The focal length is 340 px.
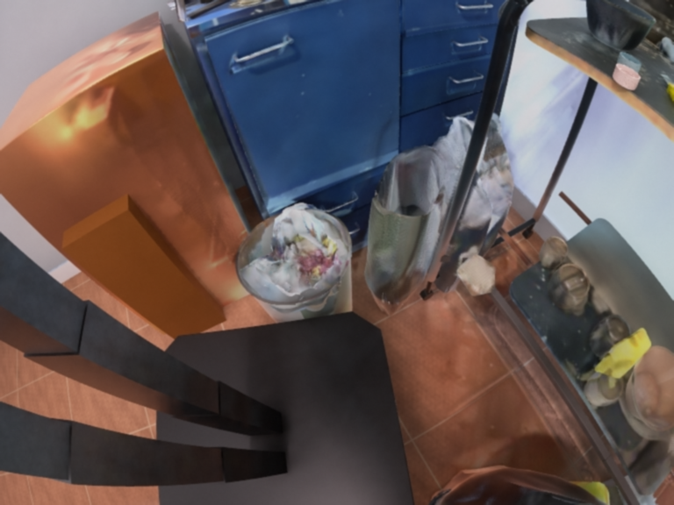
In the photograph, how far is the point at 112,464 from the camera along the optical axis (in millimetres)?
188

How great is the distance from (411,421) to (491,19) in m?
1.133

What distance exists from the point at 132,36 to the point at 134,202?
0.412 m

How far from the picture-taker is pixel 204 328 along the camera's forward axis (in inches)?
44.19

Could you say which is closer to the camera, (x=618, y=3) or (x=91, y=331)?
(x=91, y=331)

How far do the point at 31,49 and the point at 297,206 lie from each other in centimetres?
101.9

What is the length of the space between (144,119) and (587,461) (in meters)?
1.495

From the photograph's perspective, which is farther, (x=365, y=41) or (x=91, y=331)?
(x=365, y=41)

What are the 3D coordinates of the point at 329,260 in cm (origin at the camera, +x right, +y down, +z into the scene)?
(-1.9, 2.1, 87.7)

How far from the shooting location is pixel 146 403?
338 mm

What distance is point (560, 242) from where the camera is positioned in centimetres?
73.7

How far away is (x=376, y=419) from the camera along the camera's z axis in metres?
0.702

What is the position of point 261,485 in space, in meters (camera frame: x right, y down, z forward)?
(-0.168, 0.521, 0.636)

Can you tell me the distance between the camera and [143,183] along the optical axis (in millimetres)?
680

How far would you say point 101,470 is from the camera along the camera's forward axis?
0.173 meters

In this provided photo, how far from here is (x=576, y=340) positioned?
64.2 cm

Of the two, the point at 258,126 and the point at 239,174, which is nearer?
the point at 258,126
